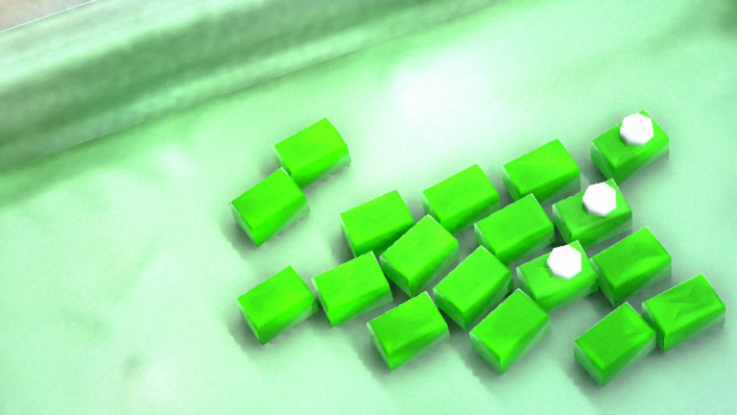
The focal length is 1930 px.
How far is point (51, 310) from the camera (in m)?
0.415
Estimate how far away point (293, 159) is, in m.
0.415
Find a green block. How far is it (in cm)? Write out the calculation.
Location: (512, 225)
Edge pixels: (502, 208), (527, 256)
Apparent span = sqrt((527 - 502)^2 + (256 - 208)^2) = 54 px
Real span ≈ 1.2 cm
Depth = focal length * real span / apparent span = 1930 * 1.2 / 54 = 42.9 cm
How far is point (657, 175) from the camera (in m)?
0.411
